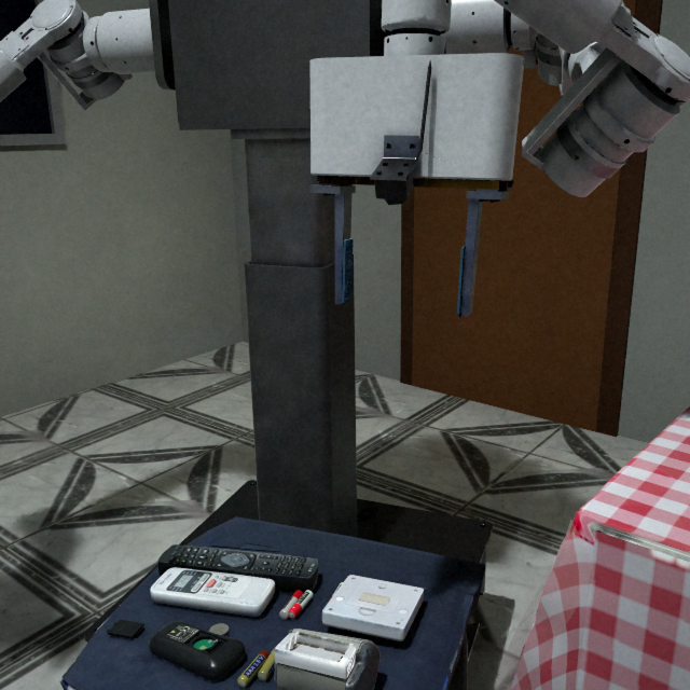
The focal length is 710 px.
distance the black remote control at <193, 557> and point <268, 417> 14.5 in
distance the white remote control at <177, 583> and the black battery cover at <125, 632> 3.0 in
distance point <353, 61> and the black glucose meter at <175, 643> 21.3 in
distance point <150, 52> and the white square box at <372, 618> 34.7 in
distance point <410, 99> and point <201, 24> 23.6 in
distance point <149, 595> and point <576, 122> 26.0 in
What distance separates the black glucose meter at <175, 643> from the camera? 26.5 in
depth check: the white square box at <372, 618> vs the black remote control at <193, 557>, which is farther The black remote control
